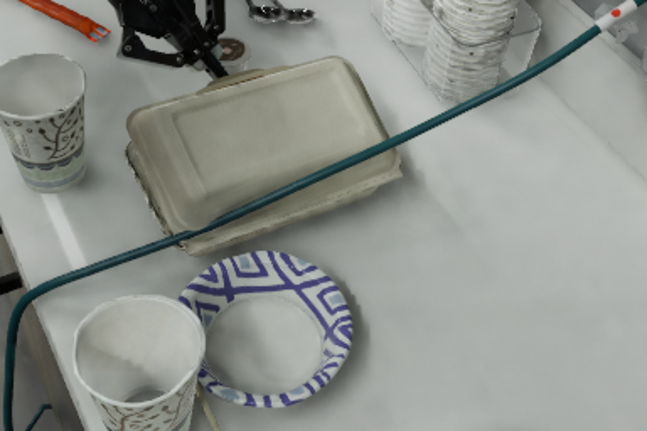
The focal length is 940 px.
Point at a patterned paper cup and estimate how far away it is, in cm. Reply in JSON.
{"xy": [133, 335], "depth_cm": 70.4}
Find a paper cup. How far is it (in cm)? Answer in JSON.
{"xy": [42, 157], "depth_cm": 84.9}
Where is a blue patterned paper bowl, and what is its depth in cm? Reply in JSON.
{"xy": [283, 305], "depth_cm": 82.3}
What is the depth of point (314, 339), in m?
0.80
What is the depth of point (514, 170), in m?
0.97
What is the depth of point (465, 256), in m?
0.88
